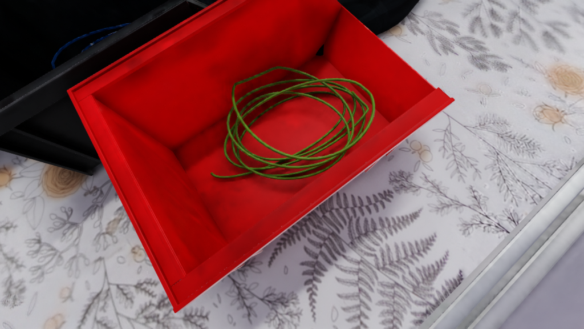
### Okay, the blue cables at (91, 33) versus the green cables at (256, 171): which one's closer to the camera?
green cables

### Need the closer of point (141, 185) and point (239, 289) to the camera.
point (141, 185)

### Let me know whether point (469, 180) is farther from the camera than 120 millimetres.
yes

### Less than 500 millimetres between the lens and point (69, 55)?
yes

### Point (74, 294) to the blue cables at (91, 33), how far (mm)?
200

### Give me the direct distance from point (536, 129) to point (69, 55). Report lengths in mm.
385

